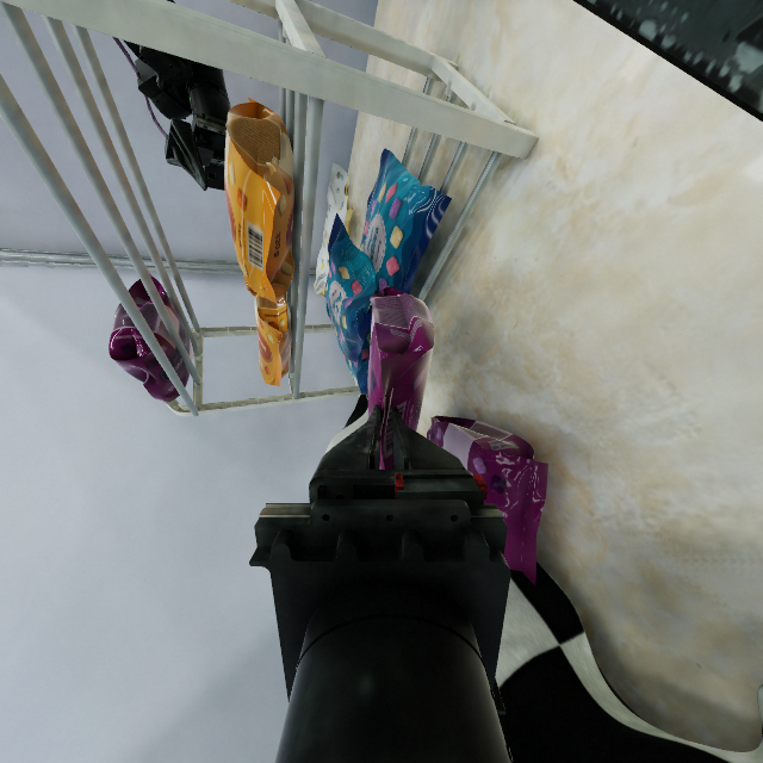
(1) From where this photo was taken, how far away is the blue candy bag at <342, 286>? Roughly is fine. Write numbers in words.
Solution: Forty-four centimetres.
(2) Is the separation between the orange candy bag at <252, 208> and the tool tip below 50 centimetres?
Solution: Yep.
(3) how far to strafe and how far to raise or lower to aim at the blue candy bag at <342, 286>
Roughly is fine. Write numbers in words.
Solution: Left by seven centimetres and up by eleven centimetres.
